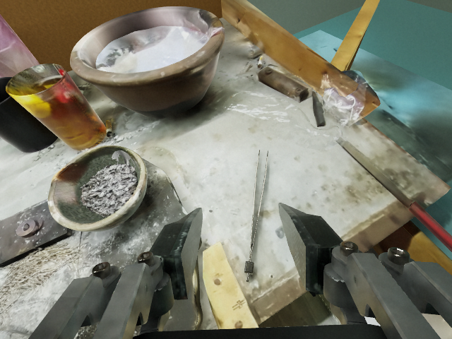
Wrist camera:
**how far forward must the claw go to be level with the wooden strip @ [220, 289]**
5.3 centimeters

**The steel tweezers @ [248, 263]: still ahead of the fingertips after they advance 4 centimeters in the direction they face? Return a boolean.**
true

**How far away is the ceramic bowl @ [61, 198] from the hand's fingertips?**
19.7 centimeters

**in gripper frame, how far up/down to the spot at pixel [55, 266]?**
down by 8.8 centimeters

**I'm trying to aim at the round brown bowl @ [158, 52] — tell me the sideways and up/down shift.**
left by 12.8 centimeters, then up by 17.0 centimeters

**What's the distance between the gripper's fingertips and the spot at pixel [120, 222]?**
13.8 centimeters

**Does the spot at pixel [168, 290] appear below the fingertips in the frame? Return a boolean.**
true

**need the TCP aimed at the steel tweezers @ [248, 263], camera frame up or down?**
down

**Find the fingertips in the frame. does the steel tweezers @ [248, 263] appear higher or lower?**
lower

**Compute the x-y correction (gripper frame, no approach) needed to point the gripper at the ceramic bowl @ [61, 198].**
left by 18.1 centimeters, then down by 2.1 centimeters

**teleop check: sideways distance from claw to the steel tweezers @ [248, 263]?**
right by 1.4 centimeters

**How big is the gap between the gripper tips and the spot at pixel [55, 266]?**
21.1 centimeters

